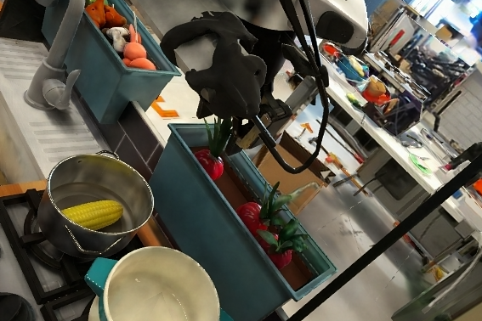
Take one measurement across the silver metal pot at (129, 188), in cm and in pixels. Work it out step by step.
True size ≈ 12.7 cm
Opposite edges: (54, 247), (126, 163)
Size in the image = √((126 − 54)² + (247 − 163)²) = 111 px
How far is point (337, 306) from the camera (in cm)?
159.8
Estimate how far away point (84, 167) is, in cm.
49.7
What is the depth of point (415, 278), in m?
2.128
